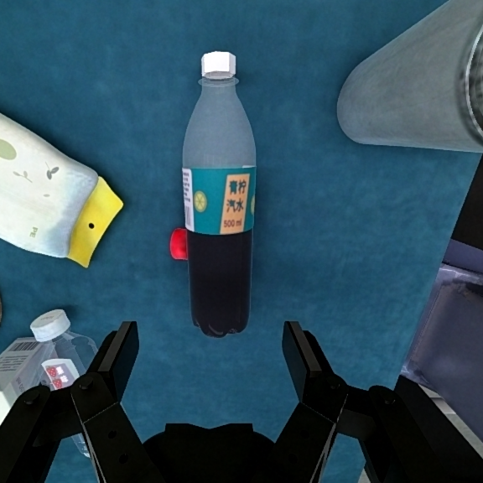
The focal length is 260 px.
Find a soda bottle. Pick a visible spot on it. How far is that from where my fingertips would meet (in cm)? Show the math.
Where the fingertips would meet: pixel (210, 327), depth ≈ 15.8 cm
Soda bottle: pixel (213, 273), depth ≈ 21.9 cm
Forward = object depth − fingertip depth = 21.9 − 15.8 = 6.1 cm
Right of the fingertips ≈ 0.2 cm
Down from the fingertips ≈ -2.5 cm
Total distance = √(forward² + right² + down²) = √(6.1² + 0.2² + (-2.5)²) = 6.6 cm
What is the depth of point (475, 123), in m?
0.11
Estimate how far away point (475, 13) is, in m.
0.11
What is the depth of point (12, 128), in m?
0.21
